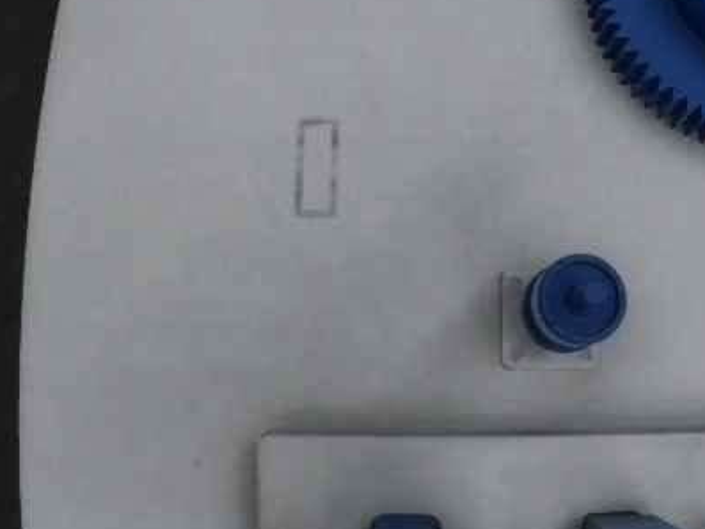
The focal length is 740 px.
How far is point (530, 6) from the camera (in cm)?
13.5
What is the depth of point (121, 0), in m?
0.135
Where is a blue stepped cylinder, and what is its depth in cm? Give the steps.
Location: (553, 302)
Opposite edges: (552, 263), (592, 344)
Size in pixels = √((592 - 552)² + (344 - 263)²) = 90 px
True size ≈ 1.3 cm
Depth = focal length × true size / size in pixels = 740 × 1.3 / 90 = 10.7 cm
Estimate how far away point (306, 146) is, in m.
0.133
